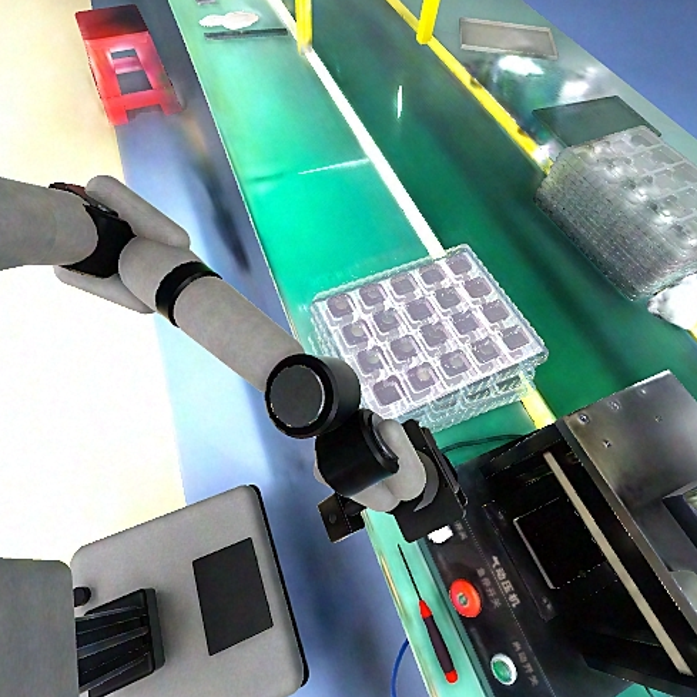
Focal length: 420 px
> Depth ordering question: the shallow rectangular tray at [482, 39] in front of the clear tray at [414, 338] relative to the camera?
No
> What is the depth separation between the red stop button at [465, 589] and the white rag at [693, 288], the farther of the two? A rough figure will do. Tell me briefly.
32 cm more distance.
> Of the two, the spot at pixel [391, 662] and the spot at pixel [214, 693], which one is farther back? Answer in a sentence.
That would be the spot at pixel [391, 662].
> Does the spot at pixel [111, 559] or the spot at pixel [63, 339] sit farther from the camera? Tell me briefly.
The spot at pixel [63, 339].
